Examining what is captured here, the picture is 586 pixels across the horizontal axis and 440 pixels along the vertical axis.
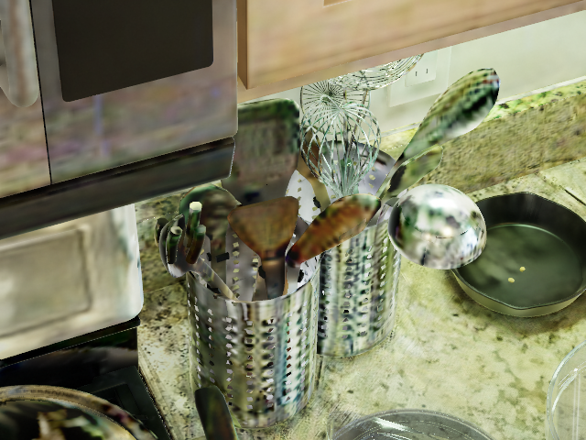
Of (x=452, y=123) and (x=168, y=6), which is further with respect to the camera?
(x=452, y=123)

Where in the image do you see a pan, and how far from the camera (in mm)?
(209, 412), 1428 mm

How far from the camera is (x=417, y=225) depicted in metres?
1.45

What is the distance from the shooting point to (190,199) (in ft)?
4.73

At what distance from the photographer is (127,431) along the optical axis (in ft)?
4.76

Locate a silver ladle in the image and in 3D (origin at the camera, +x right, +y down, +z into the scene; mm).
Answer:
(439, 210), at (126, -8, 1451)

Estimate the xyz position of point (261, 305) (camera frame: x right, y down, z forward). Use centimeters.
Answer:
(-2.7, 7.4, 145.7)

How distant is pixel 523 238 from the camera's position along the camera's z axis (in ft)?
5.78

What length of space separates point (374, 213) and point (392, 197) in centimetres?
6.7

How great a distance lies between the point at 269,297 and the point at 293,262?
5.7cm

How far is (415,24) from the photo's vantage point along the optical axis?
117.8 centimetres

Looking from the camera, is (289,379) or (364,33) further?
(289,379)

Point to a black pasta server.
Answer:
(184, 258)

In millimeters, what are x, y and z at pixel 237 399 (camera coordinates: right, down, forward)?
(-51, 164, 1549)

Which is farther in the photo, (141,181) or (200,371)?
(200,371)

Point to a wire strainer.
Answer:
(329,91)

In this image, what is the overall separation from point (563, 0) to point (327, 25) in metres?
0.19

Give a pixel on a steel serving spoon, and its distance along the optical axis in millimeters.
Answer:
(453, 107), 1532 millimeters

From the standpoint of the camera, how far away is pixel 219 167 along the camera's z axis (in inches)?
43.31

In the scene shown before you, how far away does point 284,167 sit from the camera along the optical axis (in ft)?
4.90

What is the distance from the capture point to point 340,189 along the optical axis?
5.104ft

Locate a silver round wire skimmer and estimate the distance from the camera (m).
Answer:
(363, 89), 1.563 m

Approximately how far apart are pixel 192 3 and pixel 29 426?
0.55 m
